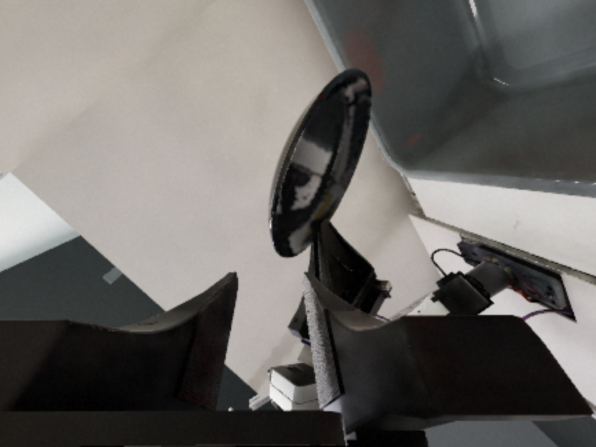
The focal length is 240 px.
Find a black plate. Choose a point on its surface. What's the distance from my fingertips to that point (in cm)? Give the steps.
Where the fingertips would meet: pixel (269, 269), depth ~ 14.4 cm
Black plate: pixel (304, 179), depth ~ 19.6 cm
Forward = object depth - fingertip depth = 19.6 - 14.4 = 5.2 cm
Right of the fingertips ~ 2.7 cm
Down from the fingertips ~ -6.6 cm
Straight-line distance = sqrt(forward**2 + right**2 + down**2) = sqrt(5.2**2 + 2.7**2 + (-6.6)**2) = 8.8 cm
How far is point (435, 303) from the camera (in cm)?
49.1
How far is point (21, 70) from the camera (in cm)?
37.8
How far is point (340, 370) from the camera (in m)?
0.074
